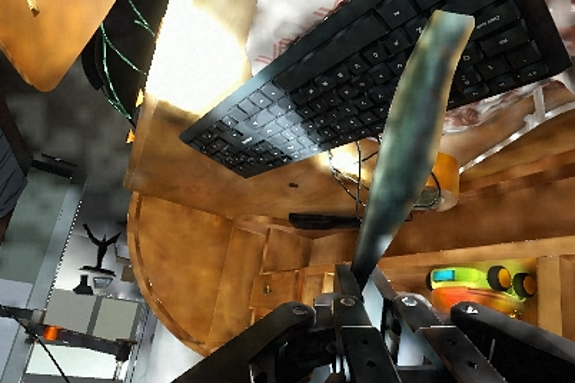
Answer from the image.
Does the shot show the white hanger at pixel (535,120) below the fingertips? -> No
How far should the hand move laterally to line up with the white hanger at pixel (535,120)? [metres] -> 0.232 m right
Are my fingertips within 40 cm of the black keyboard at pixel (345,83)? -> Yes
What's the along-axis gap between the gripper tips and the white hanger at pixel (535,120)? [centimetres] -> 23.4 cm
